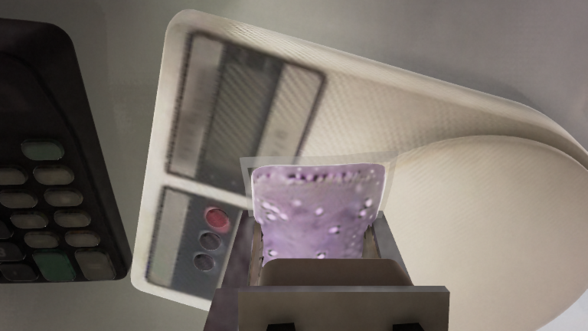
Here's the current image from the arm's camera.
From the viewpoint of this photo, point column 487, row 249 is 20.1 cm away.
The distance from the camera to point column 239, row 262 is 12.7 cm.
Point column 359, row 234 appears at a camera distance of 14.5 cm.
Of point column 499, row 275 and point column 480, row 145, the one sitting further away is point column 499, row 275.
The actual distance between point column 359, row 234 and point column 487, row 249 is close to 9.0 cm.
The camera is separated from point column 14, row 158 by 19.1 cm.
